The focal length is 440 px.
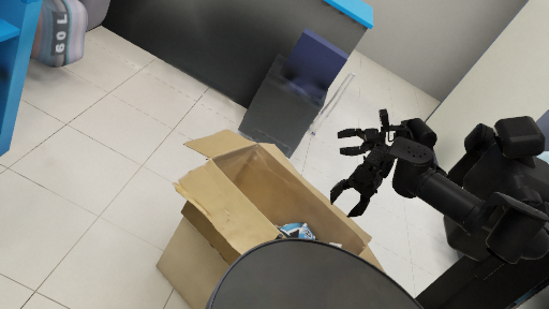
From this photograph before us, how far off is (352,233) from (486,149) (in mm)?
575

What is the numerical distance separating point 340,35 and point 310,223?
1.66m

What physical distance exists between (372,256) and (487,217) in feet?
2.44

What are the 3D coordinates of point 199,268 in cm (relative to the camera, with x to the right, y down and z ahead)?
(-30.4, 46.6, 179.0)

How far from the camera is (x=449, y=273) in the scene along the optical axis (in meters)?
1.69

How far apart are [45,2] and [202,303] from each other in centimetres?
167.0

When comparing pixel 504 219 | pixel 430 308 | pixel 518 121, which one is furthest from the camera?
pixel 430 308

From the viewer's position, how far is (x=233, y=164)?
6.008ft

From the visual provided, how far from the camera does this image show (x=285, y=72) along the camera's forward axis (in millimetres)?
2855

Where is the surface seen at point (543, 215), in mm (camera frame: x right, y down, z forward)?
(569, 128, 930)

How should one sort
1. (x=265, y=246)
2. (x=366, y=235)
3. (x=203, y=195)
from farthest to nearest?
(x=366, y=235), (x=203, y=195), (x=265, y=246)

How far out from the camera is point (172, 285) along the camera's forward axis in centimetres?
191.6

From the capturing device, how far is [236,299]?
1.05 meters

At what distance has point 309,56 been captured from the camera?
277.3cm

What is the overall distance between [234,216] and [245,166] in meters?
0.45

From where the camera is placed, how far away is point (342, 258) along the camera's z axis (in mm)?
1361

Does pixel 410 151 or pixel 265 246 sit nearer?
pixel 410 151

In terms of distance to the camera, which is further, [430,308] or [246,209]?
[430,308]

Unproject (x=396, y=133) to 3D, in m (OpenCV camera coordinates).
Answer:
(0.459, -0.079, 1.657)

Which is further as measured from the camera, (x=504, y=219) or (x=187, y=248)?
(x=187, y=248)

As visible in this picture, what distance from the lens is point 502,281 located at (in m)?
1.52

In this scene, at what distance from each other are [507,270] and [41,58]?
2394 mm

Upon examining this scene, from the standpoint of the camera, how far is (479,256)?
146.9 centimetres
